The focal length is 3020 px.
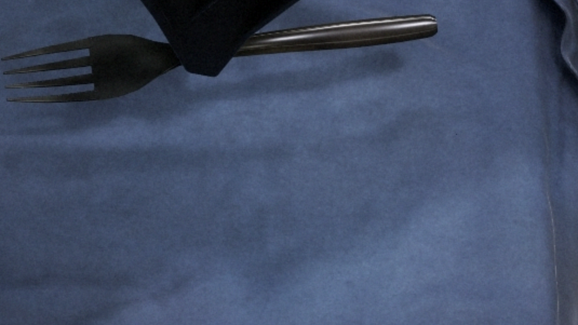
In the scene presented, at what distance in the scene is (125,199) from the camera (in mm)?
1092

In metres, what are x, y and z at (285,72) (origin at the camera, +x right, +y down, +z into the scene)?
(-0.001, -0.034, 1.133)

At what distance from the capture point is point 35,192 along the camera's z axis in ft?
3.581

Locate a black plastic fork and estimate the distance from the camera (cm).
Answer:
[106, 59], 108.8 cm

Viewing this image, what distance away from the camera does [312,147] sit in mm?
1112

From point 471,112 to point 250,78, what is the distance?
84mm

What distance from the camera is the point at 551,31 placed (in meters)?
1.164

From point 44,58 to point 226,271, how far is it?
0.120m

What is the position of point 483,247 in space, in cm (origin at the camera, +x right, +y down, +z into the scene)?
(7.0, 3.1, 108.6)

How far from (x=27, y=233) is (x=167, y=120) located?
0.074 metres

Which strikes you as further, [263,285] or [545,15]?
[545,15]

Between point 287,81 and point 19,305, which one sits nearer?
point 19,305

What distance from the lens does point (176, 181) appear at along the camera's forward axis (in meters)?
1.098

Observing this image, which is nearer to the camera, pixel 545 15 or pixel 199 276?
pixel 199 276

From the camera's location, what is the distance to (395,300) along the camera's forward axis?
107.0cm

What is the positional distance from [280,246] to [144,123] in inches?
2.93

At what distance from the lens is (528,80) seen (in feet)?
3.735

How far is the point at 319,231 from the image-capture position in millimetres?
1088
